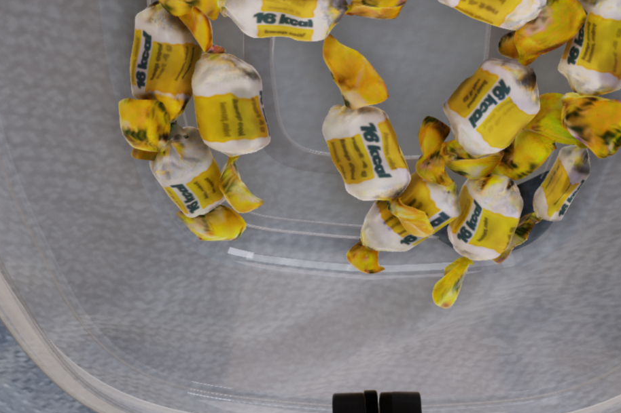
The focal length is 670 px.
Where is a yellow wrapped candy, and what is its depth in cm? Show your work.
Location: (475, 118)
Edge pixels: (483, 61), (540, 105)
Size in the image = √((540 - 483)² + (105 - 61)²) = 72 px
Real size ≈ 1.8 cm
Depth = focal length · real size / size in the image = 670 · 1.8 / 72 = 16.8 cm
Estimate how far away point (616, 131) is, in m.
0.16
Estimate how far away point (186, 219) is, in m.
0.19
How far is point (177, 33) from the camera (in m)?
0.15
